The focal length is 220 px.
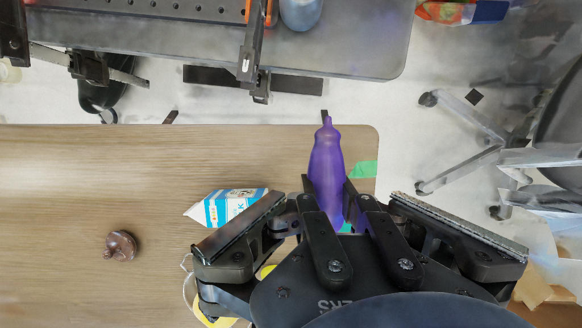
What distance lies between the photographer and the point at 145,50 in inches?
10.31

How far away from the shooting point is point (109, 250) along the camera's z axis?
302mm

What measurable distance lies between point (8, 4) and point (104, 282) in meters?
0.37

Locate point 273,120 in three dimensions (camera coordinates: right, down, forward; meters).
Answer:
(-0.077, -0.193, 0.973)

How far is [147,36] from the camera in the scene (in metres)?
0.26

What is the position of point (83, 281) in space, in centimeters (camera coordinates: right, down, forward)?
(-32.8, 18.4, 34.5)

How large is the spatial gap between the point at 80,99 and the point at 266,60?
89.7 centimetres

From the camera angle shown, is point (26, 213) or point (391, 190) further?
point (391, 190)

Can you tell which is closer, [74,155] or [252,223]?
[252,223]

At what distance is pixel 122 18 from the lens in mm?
256

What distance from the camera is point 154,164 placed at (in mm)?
310

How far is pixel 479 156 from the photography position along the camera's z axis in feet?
2.82

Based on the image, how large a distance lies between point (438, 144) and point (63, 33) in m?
1.18

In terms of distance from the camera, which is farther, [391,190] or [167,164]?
[391,190]

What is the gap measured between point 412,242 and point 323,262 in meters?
0.08

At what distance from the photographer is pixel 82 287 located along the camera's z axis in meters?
0.35

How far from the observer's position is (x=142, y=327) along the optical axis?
1.179ft
